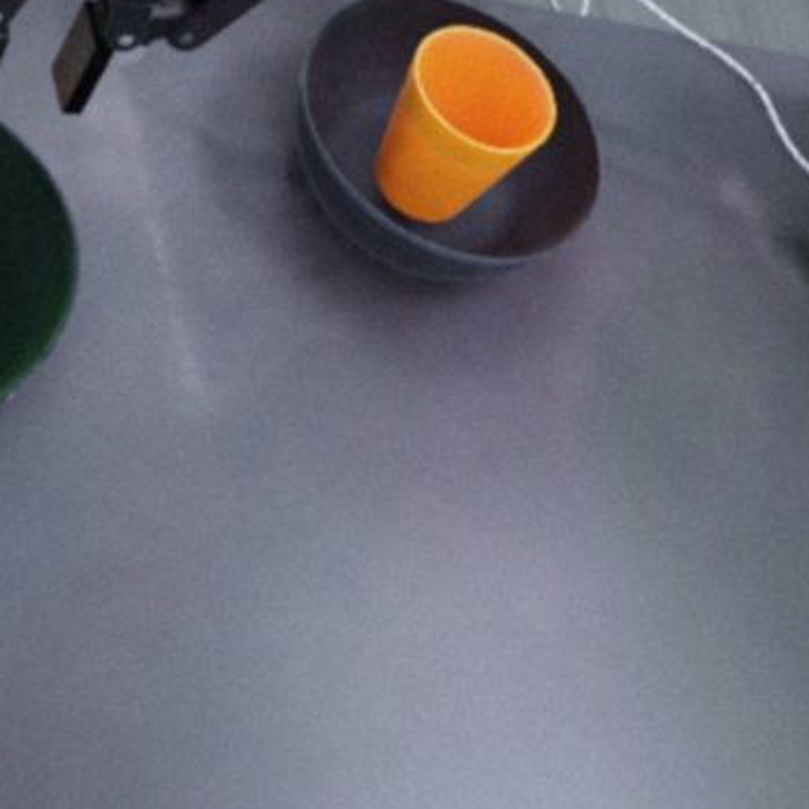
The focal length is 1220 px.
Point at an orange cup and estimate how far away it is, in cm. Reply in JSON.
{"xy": [487, 110], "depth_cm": 66.4}
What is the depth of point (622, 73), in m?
0.802
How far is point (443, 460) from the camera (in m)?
0.610
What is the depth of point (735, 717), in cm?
60.3
